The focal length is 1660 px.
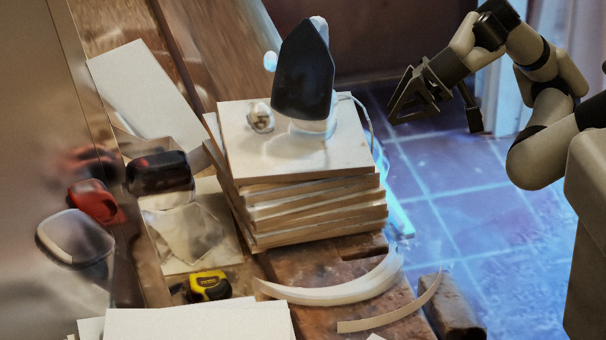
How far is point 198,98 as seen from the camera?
11.343 ft

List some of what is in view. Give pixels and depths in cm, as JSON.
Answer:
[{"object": "rectangular panel", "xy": [212, 128], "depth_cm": 314.2}, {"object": "electric iron", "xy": [318, 100], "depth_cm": 300.5}, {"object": "black rounded block", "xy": [166, 180], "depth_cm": 318.6}, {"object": "irregular flat sheet", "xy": [191, 236], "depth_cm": 314.5}]

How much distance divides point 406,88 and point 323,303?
0.54 m

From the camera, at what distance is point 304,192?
3.04 metres

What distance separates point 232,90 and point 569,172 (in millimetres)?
1072

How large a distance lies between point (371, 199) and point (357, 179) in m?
0.05

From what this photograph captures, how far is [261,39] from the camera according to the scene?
362.4 cm

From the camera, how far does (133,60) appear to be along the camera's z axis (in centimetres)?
354.0

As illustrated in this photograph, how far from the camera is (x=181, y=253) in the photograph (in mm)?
3125

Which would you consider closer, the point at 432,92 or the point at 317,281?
the point at 432,92

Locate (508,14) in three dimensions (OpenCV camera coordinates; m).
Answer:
(0.327, -0.249, 2.654)

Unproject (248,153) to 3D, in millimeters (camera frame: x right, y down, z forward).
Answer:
(-101, -30, 3050)

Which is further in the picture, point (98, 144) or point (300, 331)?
point (98, 144)

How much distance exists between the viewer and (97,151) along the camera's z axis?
329.6 centimetres

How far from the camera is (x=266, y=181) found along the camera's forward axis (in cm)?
300.8

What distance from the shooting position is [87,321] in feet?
9.09

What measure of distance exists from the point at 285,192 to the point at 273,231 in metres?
0.08
